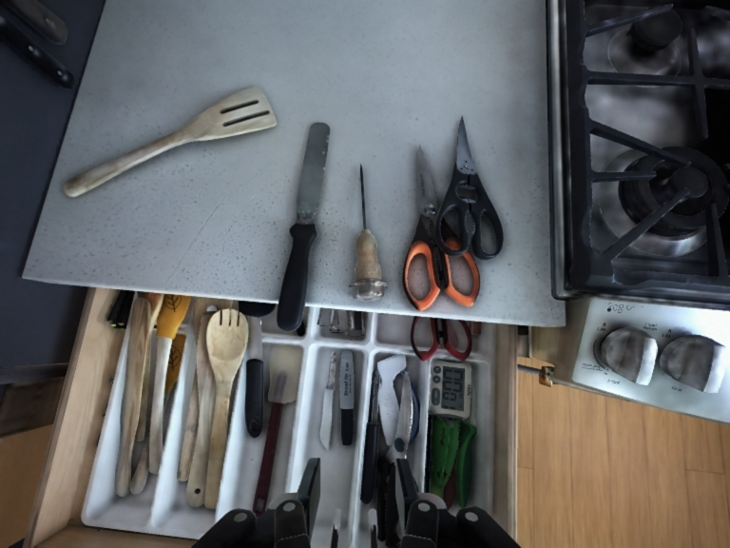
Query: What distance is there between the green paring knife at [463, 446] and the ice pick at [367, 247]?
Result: 34.4 cm.
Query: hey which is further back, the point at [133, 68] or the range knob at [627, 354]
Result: The point at [133, 68].
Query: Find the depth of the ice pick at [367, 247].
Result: 36.8 cm.
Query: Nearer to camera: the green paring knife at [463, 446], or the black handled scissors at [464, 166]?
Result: The black handled scissors.
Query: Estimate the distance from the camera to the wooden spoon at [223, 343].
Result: 47.1 cm.
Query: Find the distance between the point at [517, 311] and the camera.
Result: 37.7 cm.
